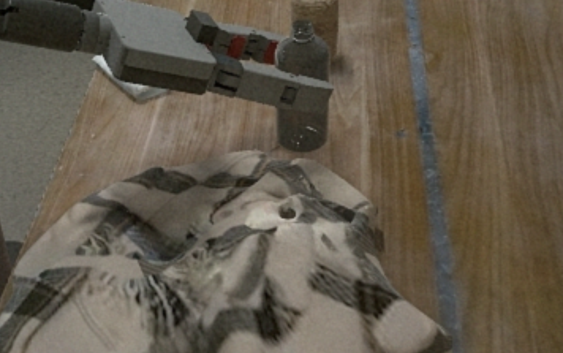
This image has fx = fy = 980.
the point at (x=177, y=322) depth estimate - 1.00 metres
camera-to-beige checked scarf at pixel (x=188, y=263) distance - 1.05 metres
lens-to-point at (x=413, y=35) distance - 1.50 metres
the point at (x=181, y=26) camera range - 1.16 metres
